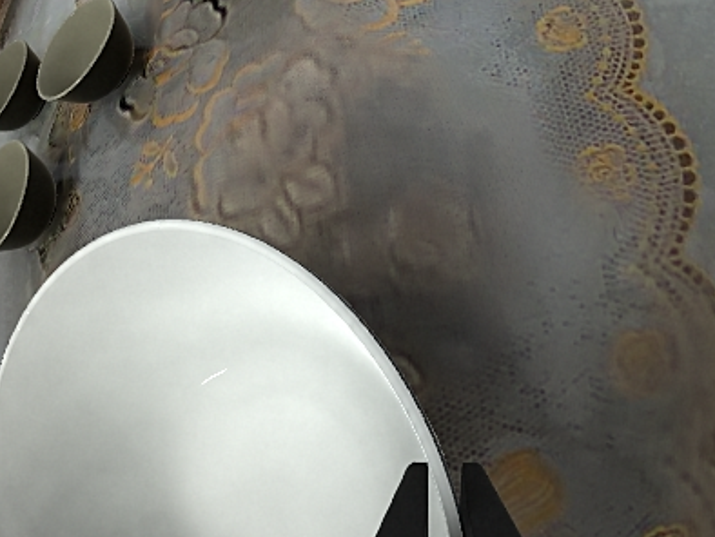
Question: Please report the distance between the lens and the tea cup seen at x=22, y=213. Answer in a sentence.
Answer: It's about 24.3 centimetres away.

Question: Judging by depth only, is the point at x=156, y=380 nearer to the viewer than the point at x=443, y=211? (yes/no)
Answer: Yes

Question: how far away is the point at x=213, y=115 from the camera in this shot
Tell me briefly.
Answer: Depth: 24.0 centimetres.

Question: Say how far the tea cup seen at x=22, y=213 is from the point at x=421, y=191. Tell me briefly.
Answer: Roughly 19.7 centimetres in a straight line.

